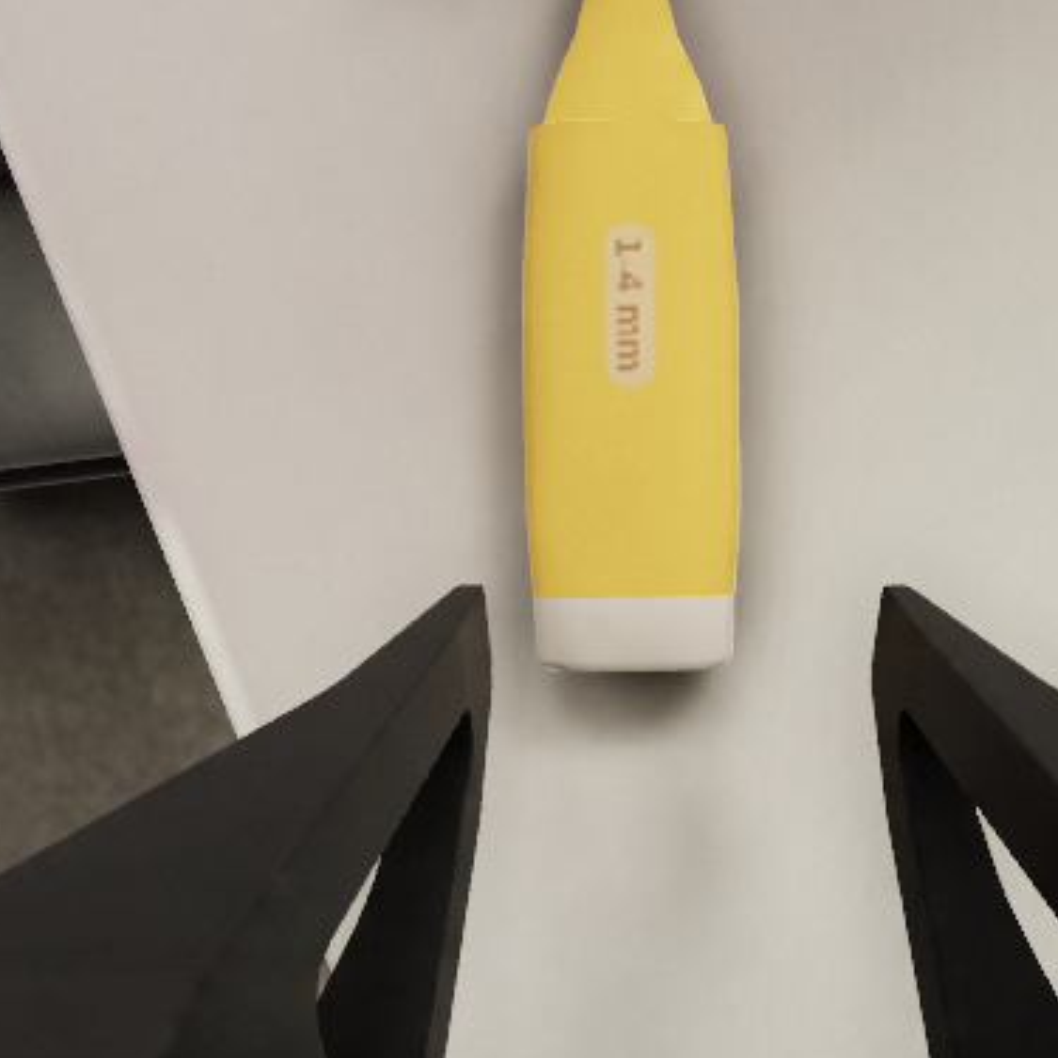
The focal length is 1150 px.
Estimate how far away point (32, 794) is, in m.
0.86
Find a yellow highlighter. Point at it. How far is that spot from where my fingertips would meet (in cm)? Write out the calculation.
Where the fingertips would meet: at (682, 628), depth ≈ 13.2 cm
Yellow highlighter: at (599, 579), depth ≈ 14.3 cm
Forward = object depth − fingertip depth = 14.3 − 13.2 = 1.1 cm
Right of the fingertips ≈ -1.0 cm
Down from the fingertips ≈ -0.5 cm
Straight-line distance = √(forward² + right² + down²) = √(1.1² + (-1.0)² + (-0.5)²) = 1.6 cm
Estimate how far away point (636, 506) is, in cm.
14.3
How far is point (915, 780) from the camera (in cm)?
11.8
